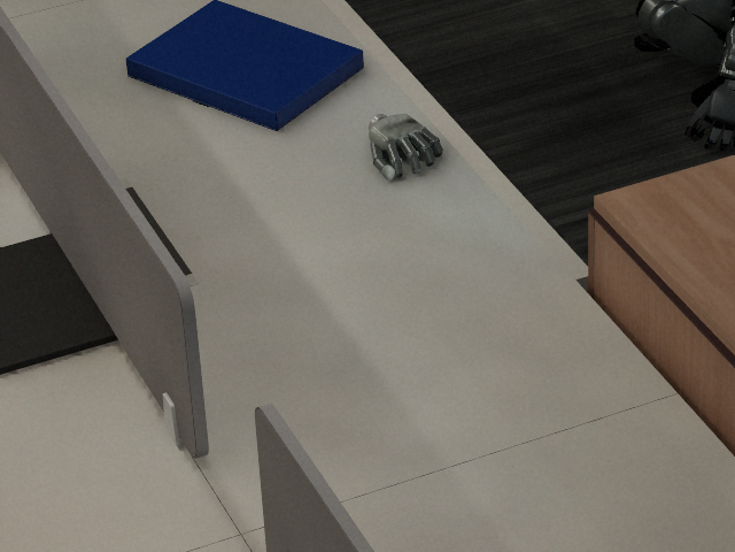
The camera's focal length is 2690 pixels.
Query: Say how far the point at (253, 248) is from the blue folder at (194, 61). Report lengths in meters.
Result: 0.51
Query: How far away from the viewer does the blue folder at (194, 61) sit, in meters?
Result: 4.42
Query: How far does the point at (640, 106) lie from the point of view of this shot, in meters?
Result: 5.72
